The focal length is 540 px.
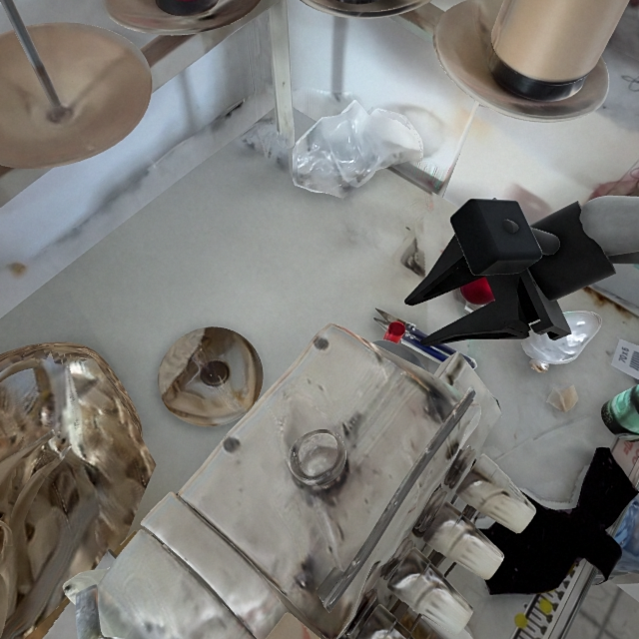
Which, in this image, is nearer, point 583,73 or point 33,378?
point 583,73

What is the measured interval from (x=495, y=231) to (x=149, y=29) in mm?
274

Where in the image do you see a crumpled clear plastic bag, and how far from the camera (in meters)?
(372, 138), 0.595 meters

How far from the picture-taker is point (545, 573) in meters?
0.42

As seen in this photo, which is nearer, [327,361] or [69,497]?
[327,361]

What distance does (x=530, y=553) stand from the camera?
1.396 ft

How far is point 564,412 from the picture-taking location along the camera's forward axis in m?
0.49

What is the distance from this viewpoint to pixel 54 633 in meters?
0.31

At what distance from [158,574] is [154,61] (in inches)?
13.13

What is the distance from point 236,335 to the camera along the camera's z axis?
498 mm

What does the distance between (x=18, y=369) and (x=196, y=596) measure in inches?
9.52

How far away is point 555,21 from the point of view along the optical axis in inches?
12.26

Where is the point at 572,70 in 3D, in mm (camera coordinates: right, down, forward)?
(158, -156, 336)

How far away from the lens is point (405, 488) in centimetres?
23.5

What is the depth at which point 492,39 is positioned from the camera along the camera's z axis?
0.35 meters

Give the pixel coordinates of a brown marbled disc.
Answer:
(215, 377)

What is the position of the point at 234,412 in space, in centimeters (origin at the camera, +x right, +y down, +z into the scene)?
(-7.4, 8.1, 46.6)

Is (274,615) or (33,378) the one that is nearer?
(274,615)

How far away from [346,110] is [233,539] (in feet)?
1.52
